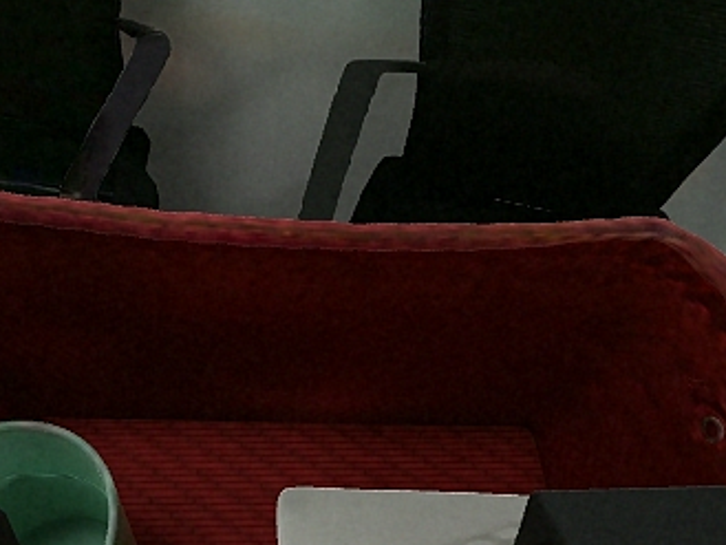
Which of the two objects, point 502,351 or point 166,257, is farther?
point 502,351

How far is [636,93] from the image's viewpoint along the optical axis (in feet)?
2.514

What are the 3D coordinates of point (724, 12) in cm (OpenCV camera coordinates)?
(39.9, -28.8, 72.9)

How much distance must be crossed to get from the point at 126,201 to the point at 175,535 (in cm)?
65.0

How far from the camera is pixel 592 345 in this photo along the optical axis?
0.334 meters

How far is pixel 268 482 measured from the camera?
33.9 cm

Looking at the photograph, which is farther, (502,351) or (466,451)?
(466,451)

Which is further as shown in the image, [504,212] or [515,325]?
[504,212]

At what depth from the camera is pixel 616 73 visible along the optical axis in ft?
2.485

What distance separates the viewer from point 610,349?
0.328 metres

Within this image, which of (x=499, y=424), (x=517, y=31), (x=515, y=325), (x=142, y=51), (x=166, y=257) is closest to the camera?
(x=166, y=257)

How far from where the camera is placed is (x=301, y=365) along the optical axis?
320 millimetres

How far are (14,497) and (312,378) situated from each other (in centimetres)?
15.9

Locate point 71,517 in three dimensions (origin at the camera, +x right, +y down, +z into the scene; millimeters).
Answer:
(-155, 131, 298)

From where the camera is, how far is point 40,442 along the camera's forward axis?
232mm

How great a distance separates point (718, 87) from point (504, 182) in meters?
0.269

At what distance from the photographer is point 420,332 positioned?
12.16 inches

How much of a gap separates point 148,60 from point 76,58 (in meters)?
0.167

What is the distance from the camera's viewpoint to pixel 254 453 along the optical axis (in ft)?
1.143

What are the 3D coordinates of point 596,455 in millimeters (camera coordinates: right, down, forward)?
(125, 100, 332)

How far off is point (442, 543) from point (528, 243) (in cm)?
13.1

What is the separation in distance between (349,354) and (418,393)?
0.060 m

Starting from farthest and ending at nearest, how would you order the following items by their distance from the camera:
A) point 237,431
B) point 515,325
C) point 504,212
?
1. point 504,212
2. point 237,431
3. point 515,325
